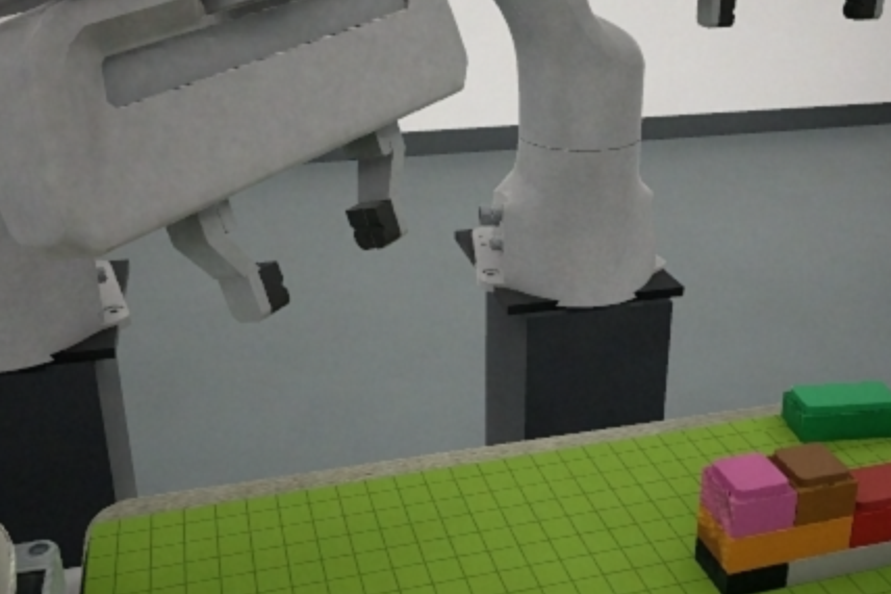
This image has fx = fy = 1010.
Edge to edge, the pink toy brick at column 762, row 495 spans 44mm.
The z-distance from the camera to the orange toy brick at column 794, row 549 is 470mm.
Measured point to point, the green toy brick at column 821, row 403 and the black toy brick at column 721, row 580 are 165mm apart.
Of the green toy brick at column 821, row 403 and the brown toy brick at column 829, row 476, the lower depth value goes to the brown toy brick.
